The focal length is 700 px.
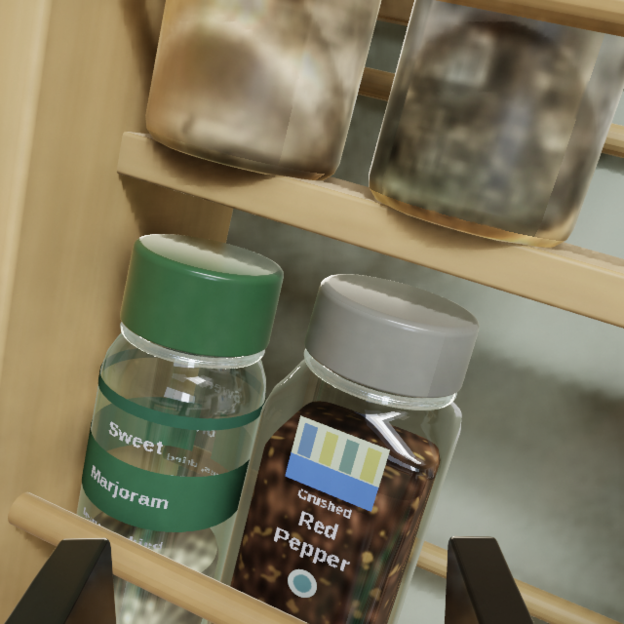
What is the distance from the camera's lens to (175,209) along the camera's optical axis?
187mm

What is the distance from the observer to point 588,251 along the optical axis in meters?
0.152

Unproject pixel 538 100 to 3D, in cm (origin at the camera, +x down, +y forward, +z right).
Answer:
(-3.6, 12.0, 3.9)

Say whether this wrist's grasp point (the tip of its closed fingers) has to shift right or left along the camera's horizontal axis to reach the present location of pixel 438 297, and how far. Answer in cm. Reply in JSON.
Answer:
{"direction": "right", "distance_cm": 3.4}

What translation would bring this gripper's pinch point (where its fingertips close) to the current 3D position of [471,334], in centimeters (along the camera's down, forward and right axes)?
(-3.8, 3.1, 3.8)

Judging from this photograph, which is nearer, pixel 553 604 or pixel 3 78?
pixel 3 78

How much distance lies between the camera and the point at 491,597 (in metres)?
0.089

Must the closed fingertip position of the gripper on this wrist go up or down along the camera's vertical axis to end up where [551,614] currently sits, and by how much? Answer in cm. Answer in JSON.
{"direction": "down", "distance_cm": 4.2}

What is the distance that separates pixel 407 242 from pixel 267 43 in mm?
46

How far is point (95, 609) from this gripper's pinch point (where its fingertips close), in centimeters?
2.8

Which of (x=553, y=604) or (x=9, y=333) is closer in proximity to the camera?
(x=9, y=333)

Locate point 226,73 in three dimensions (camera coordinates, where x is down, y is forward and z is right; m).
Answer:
(-0.046, 0.134, -0.016)

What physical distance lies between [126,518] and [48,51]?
0.335 ft

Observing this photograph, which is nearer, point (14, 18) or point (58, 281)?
point (14, 18)

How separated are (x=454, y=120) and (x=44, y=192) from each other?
3.14 inches

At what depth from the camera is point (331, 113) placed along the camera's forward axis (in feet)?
0.471

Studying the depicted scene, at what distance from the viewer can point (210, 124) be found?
5.39 inches

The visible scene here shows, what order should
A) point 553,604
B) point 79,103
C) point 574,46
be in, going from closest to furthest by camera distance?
point 574,46 → point 79,103 → point 553,604

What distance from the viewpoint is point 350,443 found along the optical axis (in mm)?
138

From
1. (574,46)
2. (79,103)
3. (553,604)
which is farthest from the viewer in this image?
(553,604)

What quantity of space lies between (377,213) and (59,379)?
0.273ft

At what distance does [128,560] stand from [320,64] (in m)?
0.112

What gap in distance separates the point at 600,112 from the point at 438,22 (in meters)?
0.033

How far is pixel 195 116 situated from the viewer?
0.138 m

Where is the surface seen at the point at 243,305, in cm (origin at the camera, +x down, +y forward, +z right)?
(-0.1, 15.4, -1.5)

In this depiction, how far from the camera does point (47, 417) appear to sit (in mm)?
162

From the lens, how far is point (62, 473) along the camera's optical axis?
0.176 metres
